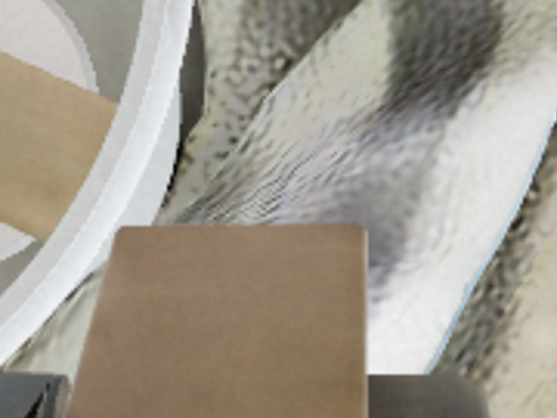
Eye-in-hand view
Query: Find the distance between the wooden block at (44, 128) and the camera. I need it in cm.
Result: 31.3 centimeters
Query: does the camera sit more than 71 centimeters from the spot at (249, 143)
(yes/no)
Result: no
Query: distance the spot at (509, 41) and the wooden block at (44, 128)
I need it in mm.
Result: 94 millimeters
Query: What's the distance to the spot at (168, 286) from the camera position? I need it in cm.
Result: 9.6 centimeters
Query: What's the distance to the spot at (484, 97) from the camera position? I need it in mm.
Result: 243 millimeters
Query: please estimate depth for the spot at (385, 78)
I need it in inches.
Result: 10.6 inches
